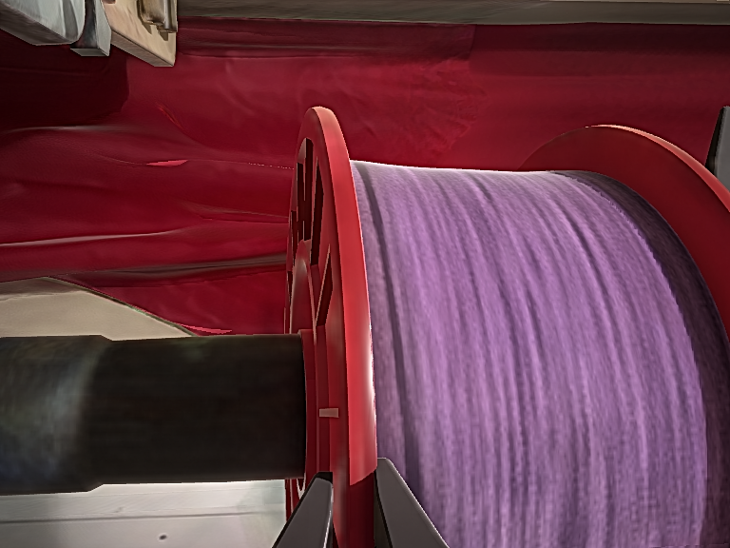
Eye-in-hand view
Which lies at a shorter distance from the camera: the spot at pixel [136, 28] or the spot at pixel [629, 178]?
[A] the spot at pixel [629, 178]
[B] the spot at pixel [136, 28]
=> A
Judging from the image, how far is the spot at pixel [136, 28] from the spot at pixel [629, 178]?
[A] 0.07 m
[B] 0.26 m
[C] 0.50 m
[D] 0.14 m
=> C
What's the depth of the spot at pixel [537, 212] in this frame?
[A] 0.28 m
[B] 0.52 m
[C] 0.15 m
=> C
Work out which of the spot at pixel [572, 150] and the spot at pixel [72, 479] is closer to the camera.
[A] the spot at pixel [72, 479]
[B] the spot at pixel [572, 150]
=> A
How much distance separates the camera from the spot at pixel [316, 265]?
[A] 0.33 m
[B] 0.48 m
[C] 0.23 m
[D] 0.16 m
=> D
depth of the spot at pixel [637, 250]
[A] 0.15 m
[B] 0.27 m
=> A
